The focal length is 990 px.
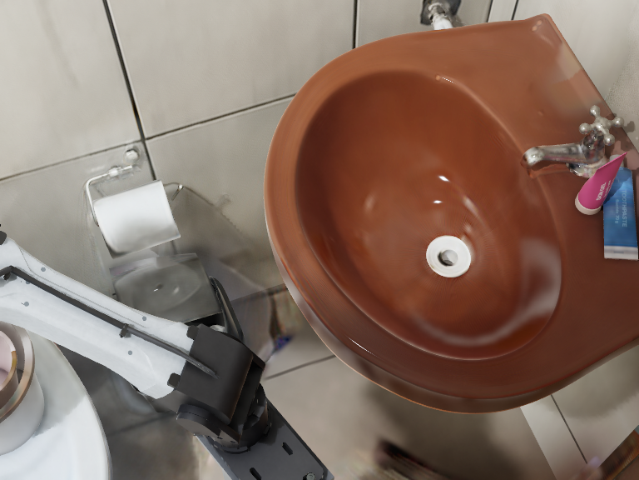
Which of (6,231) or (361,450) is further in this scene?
(361,450)

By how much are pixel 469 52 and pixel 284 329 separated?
0.843 m

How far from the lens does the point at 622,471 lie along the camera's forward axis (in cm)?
151.7

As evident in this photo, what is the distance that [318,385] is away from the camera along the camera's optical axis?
1883mm

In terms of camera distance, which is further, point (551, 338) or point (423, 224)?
point (423, 224)

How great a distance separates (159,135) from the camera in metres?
1.417

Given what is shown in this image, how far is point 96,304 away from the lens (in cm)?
85.7

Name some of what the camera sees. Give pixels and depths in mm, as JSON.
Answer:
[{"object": "blue tube", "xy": [623, 227], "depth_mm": 1114}, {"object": "white toilet paper roll", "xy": [142, 213], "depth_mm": 1425}, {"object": "silver tap handle", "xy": [602, 122], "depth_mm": 1105}, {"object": "silver paper holder", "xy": [113, 173], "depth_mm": 1434}, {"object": "pink tube", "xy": [601, 187], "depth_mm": 1085}, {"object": "silver tap spout", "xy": [581, 157], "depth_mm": 1141}]

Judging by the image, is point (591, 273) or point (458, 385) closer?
point (458, 385)

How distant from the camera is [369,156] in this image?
128.0 cm

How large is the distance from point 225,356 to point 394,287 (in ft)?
1.344

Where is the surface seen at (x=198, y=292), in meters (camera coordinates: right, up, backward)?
(-0.202, -0.087, -1.654)

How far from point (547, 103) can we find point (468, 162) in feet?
0.413

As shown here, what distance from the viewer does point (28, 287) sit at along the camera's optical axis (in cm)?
83.3

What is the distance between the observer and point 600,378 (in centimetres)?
147.6

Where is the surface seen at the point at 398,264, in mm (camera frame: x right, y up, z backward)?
(102, -32, -1287)

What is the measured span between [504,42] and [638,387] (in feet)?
1.668

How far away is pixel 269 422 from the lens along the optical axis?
3.265ft
